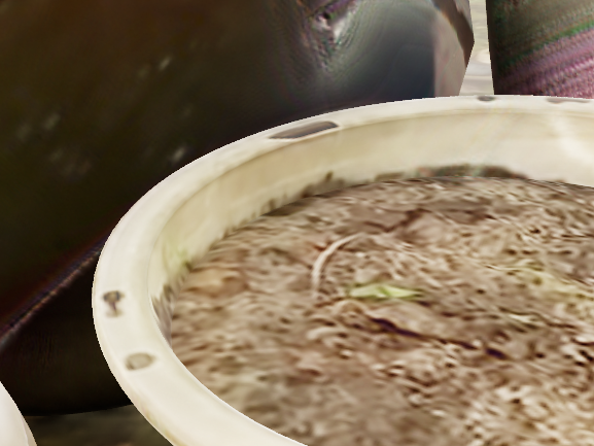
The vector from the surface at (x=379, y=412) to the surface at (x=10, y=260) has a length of 25.3 cm.
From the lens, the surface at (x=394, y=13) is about 49.1 cm away.
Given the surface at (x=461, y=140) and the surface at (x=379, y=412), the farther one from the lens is the surface at (x=461, y=140).
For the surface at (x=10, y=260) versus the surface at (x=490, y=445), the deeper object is the surface at (x=10, y=260).
